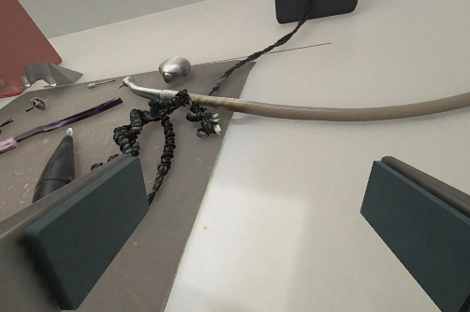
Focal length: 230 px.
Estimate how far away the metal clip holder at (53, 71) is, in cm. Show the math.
Real size: about 4.5 cm
Opposite edges: (50, 62), (50, 88)
Size in pixels = 88 - 62 = 26 px
Depth = focal length * real size / size in pixels = 230 * 4.5 / 26 = 39.8 cm
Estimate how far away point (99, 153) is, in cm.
26.2
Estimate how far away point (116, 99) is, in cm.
32.3
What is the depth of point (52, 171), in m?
0.211
